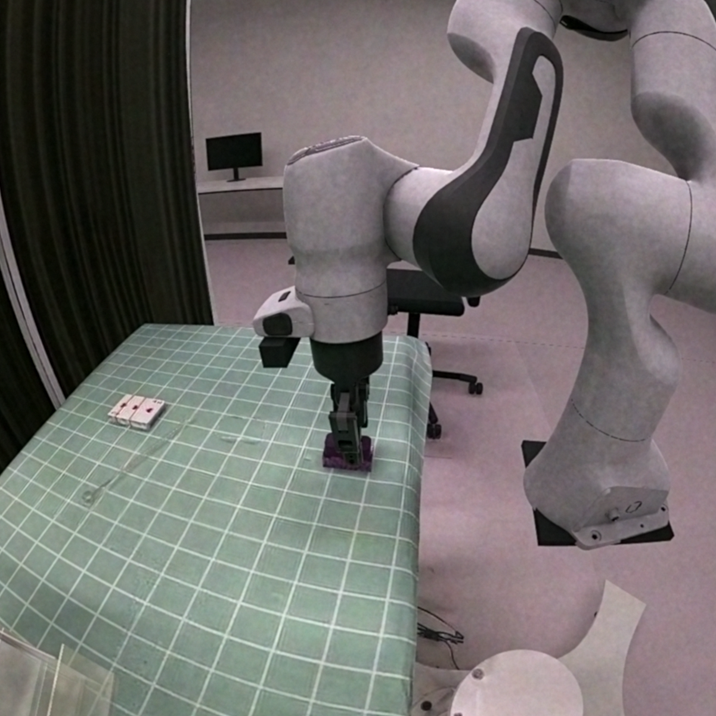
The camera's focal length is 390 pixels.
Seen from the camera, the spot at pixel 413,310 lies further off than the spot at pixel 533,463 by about 106.7 cm.
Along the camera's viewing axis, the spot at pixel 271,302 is 38.4 cm out.
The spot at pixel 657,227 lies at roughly 22.8 cm from the camera.
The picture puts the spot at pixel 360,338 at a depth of 35.3 cm.
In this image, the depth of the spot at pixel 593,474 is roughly 34.7 cm.
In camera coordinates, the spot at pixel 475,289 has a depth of 28.5 cm.
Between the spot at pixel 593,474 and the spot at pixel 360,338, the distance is 28.5 cm.
